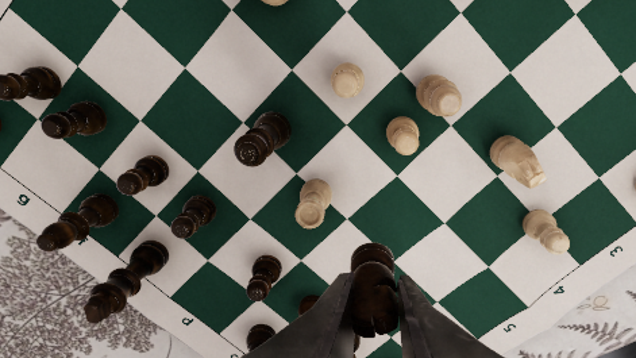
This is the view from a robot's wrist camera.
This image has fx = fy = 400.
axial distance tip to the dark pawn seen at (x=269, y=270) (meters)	0.045
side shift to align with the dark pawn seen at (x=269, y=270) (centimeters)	5.3 left
